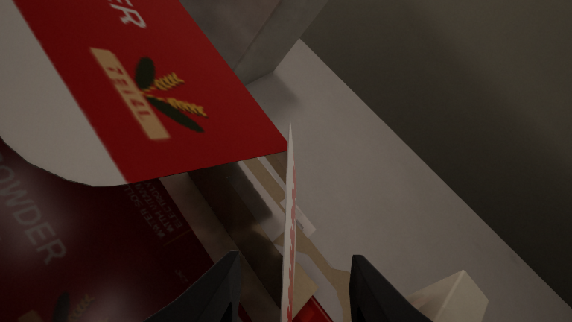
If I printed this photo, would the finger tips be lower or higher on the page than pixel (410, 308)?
Higher.
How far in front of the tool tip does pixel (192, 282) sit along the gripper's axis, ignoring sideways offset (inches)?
3.9
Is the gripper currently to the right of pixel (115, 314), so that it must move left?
Yes.
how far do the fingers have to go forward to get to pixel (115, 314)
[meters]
0.060
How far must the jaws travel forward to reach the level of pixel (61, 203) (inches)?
4.0
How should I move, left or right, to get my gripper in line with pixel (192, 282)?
left
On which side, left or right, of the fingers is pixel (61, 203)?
left
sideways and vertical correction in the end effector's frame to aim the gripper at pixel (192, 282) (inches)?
left: 2.8 and down: 4.1
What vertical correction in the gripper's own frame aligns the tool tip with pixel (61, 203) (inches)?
down: 1.8
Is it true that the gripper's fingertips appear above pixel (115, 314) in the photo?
Yes.
